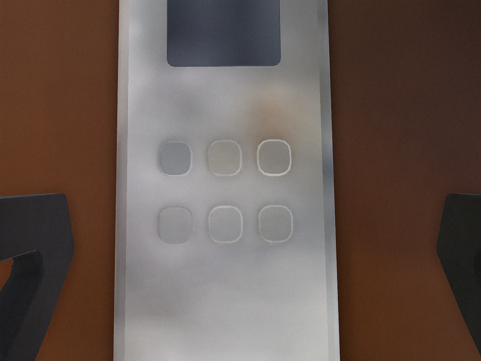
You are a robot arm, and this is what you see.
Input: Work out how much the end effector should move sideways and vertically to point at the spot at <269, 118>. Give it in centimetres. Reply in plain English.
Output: Adjust 0 cm right and 2 cm up.
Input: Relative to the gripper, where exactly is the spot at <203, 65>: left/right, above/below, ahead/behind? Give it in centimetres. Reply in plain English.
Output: You'd move 1 cm left, 3 cm up and 3 cm forward.
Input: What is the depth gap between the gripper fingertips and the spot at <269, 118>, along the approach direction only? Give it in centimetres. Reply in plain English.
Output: 2 cm or so.
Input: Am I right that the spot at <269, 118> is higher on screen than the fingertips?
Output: Yes.
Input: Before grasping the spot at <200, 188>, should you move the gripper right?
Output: no
